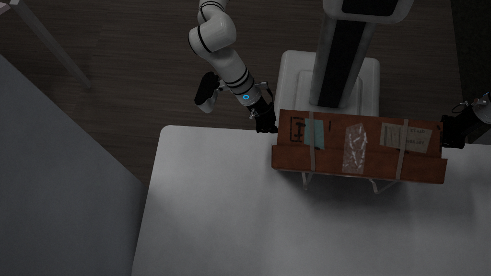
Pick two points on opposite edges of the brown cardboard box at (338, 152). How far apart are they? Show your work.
Actual size ~ 39.8 cm
Endpoints: (271, 147), (447, 161)
Size in the image = sqrt((447 - 271)**2 + (161 - 147)**2) = 177 px
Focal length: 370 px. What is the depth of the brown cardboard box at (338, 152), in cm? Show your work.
Distance from the camera = focal length * actual size / size in the image = 370 * 39.8 / 177 = 83.2 cm
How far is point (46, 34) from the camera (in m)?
1.800
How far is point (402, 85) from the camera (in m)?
2.098
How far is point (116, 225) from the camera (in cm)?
99.6
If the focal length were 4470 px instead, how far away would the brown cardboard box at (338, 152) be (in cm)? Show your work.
Distance from the camera = focal length * actual size / size in the image = 4470 * 39.8 / 177 = 1005.1 cm
